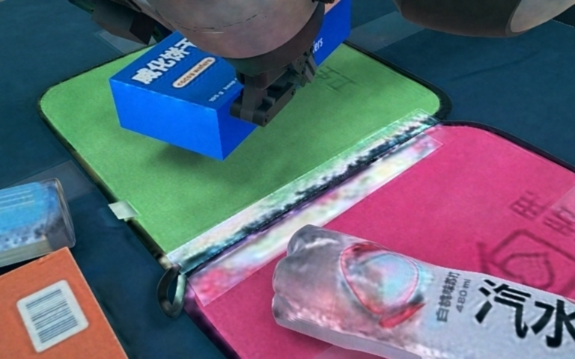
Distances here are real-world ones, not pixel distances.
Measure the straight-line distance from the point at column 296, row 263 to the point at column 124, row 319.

12.9 cm

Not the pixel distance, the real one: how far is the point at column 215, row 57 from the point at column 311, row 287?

21.4 cm

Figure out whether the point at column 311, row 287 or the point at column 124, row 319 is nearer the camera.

the point at column 311, row 287

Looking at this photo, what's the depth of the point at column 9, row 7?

77.6 cm

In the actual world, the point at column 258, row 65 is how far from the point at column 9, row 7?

53.9 cm

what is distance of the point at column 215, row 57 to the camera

48.3 cm

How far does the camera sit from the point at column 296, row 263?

35.3 cm

